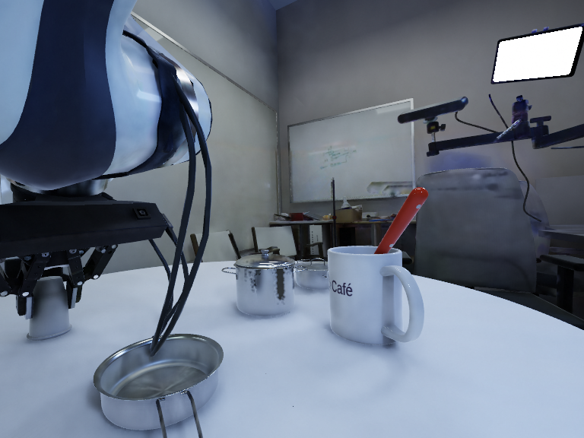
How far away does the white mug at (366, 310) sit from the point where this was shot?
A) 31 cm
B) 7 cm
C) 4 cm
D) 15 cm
A
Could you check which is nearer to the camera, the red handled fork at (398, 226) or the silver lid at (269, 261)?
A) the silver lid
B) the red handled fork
B
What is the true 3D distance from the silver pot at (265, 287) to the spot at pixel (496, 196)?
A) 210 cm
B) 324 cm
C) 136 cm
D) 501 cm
C
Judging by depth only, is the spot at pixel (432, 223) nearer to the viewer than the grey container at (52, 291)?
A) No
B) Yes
A
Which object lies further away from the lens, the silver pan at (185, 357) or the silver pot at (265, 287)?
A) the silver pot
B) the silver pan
A
